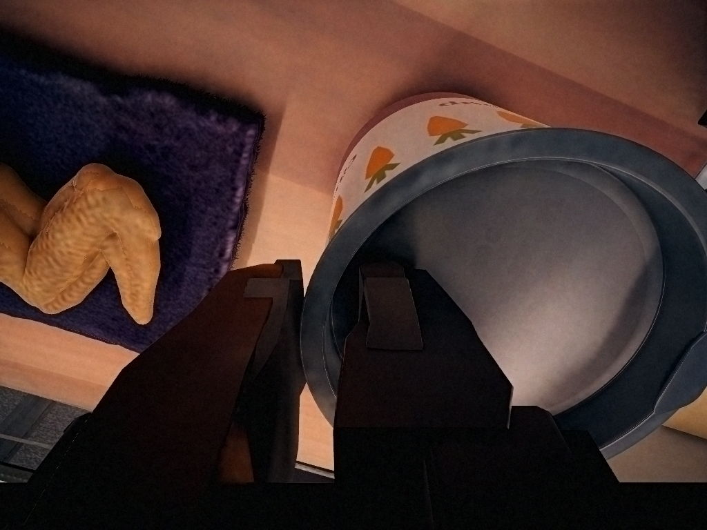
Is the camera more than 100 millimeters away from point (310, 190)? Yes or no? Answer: Yes.
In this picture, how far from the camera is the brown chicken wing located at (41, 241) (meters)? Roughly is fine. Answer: 0.12
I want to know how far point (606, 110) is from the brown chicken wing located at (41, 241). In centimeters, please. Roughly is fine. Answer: 17
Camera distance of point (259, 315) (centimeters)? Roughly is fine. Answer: 5
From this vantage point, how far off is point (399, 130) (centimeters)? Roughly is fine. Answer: 9
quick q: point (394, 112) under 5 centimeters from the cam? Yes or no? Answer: No.
